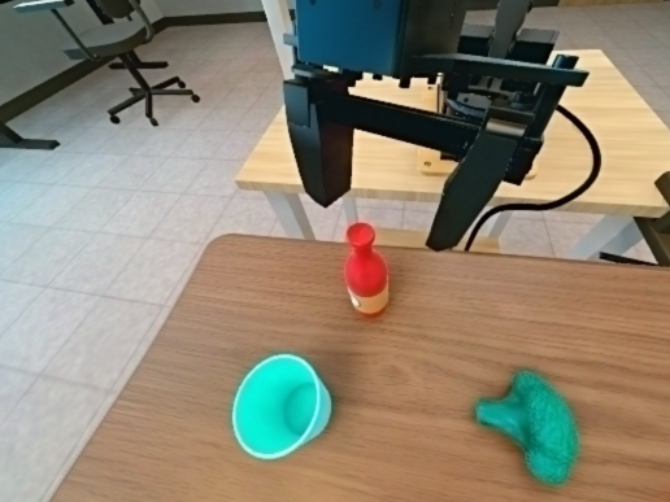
> The green broccoli at 536,401 is how far from the camera?
Close to 0.157 m.
> Distance of the red ketchup bottle at 361,275 from camera < 0.1 m? Yes or no?
No
> Assess if point 295,83 is at a larger distance from the camera than point 487,280. Yes or no?
No
> Of the two, point 185,190 and the turquoise cup at 281,394, which is closest to the camera?
The turquoise cup at 281,394 is the nearer one.
> Point 42,452 or point 94,322, which one's closer?
Point 42,452.
> Tell me if point 592,383 is beyond 0.11 m from the camera. Yes or no?
Yes
